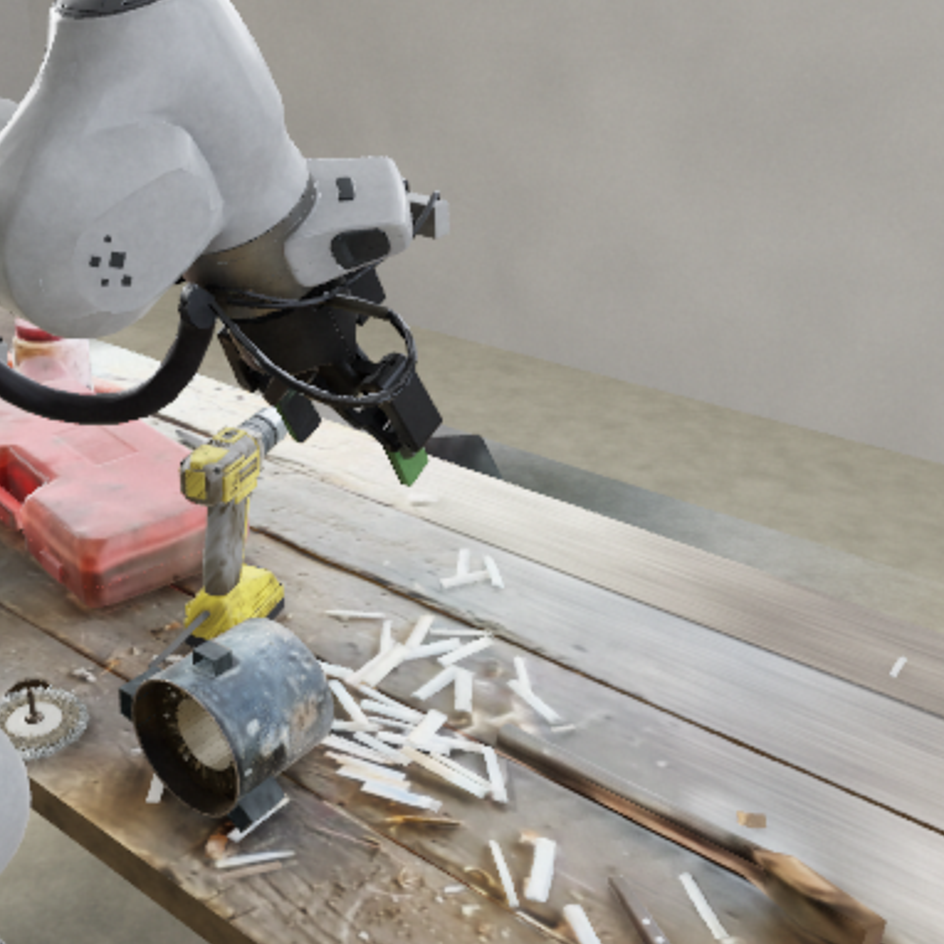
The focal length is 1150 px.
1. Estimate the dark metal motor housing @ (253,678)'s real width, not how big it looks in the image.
approx. 18.1 centimetres
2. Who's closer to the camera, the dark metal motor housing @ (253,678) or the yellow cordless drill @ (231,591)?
the dark metal motor housing
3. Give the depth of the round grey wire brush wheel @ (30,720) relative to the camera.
approx. 110.7 centimetres
